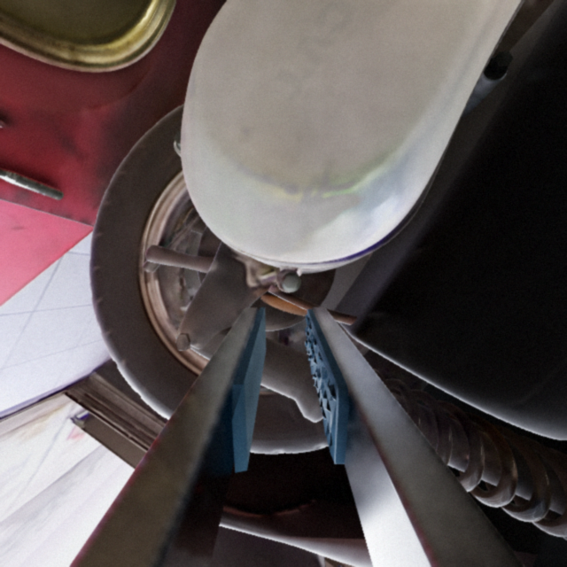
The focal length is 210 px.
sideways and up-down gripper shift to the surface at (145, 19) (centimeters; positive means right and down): (-15, -28)
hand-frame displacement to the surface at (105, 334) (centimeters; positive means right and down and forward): (-19, 6, 12)
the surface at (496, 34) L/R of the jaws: right
